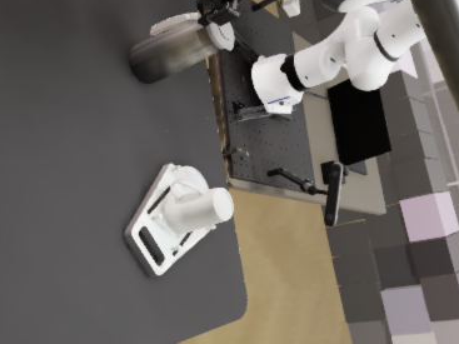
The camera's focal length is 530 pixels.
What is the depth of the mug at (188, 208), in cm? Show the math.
Real size: about 14.2 cm
Opposite edges: (166, 203), (230, 217)
Apparent size = sqrt((230 - 166)^2 + (217 - 203)^2) = 66 px
Distance = focal length * real size / apparent size = 530 * 14.2 / 66 = 114.0 cm
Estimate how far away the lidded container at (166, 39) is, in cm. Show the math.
Real size: about 11.4 cm
Opposite edges: (158, 23), (181, 69)
Apparent size = sqrt((181 - 158)^2 + (69 - 23)^2) = 51 px
Distance = focal length * real size / apparent size = 530 * 11.4 / 51 = 118.5 cm
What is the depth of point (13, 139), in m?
0.890
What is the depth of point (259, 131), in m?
1.601
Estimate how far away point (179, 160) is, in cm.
123.9
